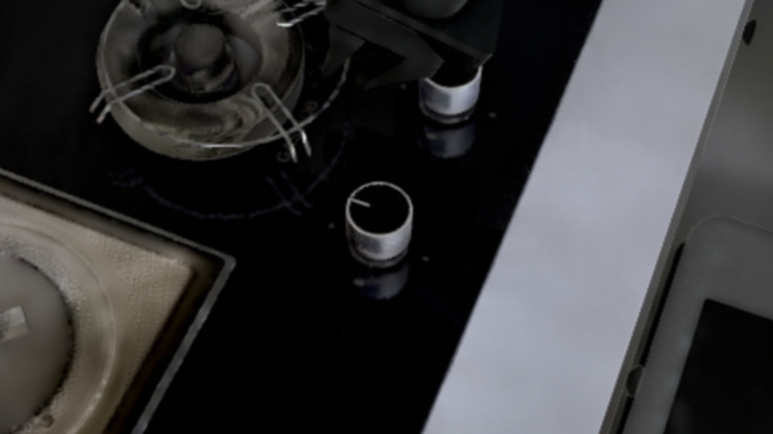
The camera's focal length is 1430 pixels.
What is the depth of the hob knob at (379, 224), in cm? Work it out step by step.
Real span ~ 4.5 cm
Edges: (379, 182), (379, 262)
Span in pixels = 262 - 182 = 80 px
Distance = focal length * real span / span in pixels = 1430 * 4.5 / 80 = 80.4 cm
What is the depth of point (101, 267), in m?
0.81
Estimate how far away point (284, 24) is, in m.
0.87
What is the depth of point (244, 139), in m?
0.85
